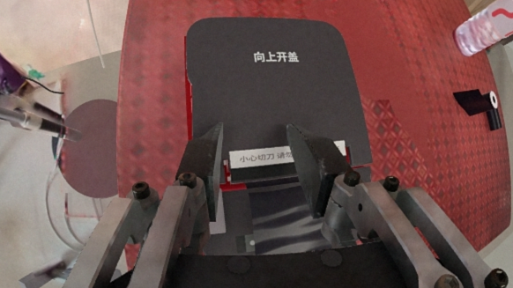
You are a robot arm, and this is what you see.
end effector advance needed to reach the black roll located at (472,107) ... 143 mm
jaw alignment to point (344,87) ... right: 61 mm and up: 17 mm
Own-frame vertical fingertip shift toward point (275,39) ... up
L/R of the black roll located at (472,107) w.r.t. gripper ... right
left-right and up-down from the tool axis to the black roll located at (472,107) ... right: 376 mm and down: 28 mm
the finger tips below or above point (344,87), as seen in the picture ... below
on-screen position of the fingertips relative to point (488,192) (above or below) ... above
